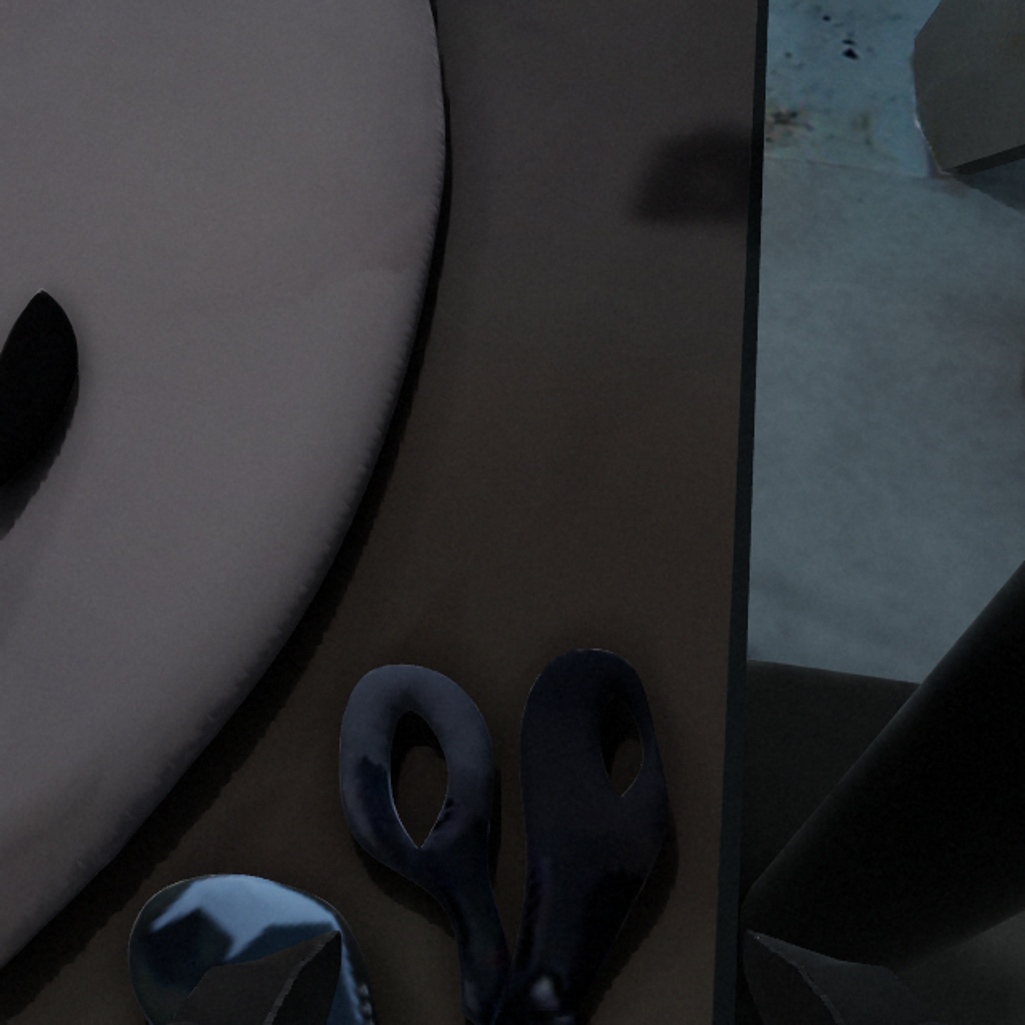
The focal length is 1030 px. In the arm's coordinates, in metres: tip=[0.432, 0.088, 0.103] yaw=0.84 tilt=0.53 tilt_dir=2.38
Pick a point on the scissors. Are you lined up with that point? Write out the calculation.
Scissors: at (569, 851)
Going straight down, the gripper lands at: (527, 1017)
Gap right in the image ≈ 0.012 m
Gap up in the image ≈ 0.039 m
Image right, in the arm's axes = (cos(yaw), sin(yaw)) = (cos(0.84), sin(0.84)) = (0.667, 0.745)
Image up, in the arm's axes = (-sin(yaw), cos(yaw)) = (-0.745, 0.667)
Move = gap right × image right + gap up × image up = 0.012 × (0.667, 0.745) + 0.039 × (-0.745, 0.667) = (-0.021, 0.035) m
Target = tip + move = (0.432, 0.088) + (-0.021, 0.035) = (0.411, 0.123) m
Distance to move = √((-0.021)² + 0.035²) = 0.041 m
Lined up (within 0.02 m)? 0.041 ≥ 0.02, so no
